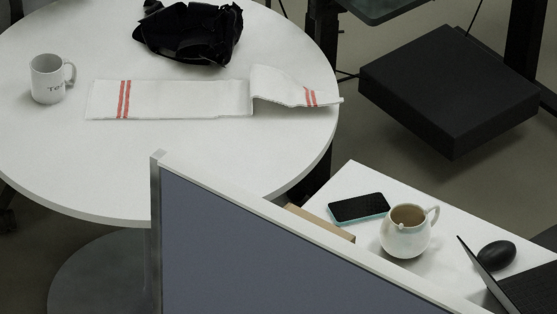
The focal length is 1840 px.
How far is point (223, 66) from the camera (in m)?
4.566
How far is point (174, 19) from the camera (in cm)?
460.8
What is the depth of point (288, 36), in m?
4.701
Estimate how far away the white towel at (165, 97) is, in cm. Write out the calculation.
True span ~ 52.6 cm
Opposite edges: (87, 105), (301, 85)
Apparent span = sqrt((301 - 87)**2 + (105 - 85)**2) = 215 px
Distance from the camera = focal length * true span / apparent span = 1840 * 52.6 / 215 = 450.2 cm
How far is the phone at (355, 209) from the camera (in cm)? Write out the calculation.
True span ~ 14.0 cm
Opposite edges: (330, 215), (387, 202)
Apparent span = sqrt((387 - 330)**2 + (215 - 202)**2) = 58 px
Distance from the camera = focal length * true span / apparent span = 1840 * 14.0 / 58 = 444.1 cm
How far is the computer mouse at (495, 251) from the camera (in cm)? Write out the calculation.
True span ~ 6.3 cm
Opposite edges: (491, 242), (504, 268)
Apparent span = sqrt((504 - 491)**2 + (268 - 242)**2) = 29 px
Distance from the camera = focal length * true span / apparent span = 1840 * 6.3 / 29 = 399.7 cm
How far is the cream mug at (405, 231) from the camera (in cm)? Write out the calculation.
True span ~ 12.7 cm
Opposite edges: (396, 257), (416, 203)
Apparent span = sqrt((416 - 396)**2 + (257 - 203)**2) = 58 px
Distance from the camera = focal length * true span / apparent span = 1840 * 12.7 / 58 = 402.9 cm
